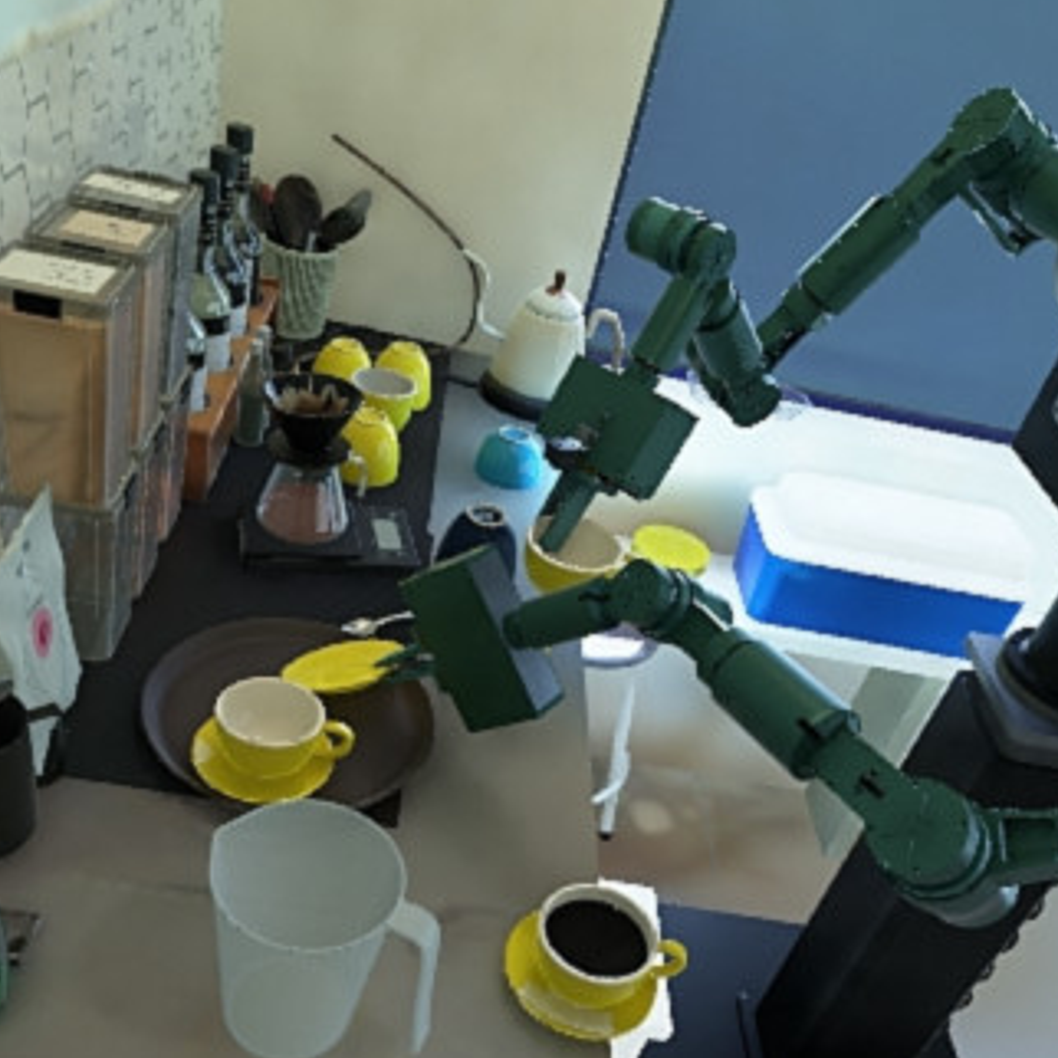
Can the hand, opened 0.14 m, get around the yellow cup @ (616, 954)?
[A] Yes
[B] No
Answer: A
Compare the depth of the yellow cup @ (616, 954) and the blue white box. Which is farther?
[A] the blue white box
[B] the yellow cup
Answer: A
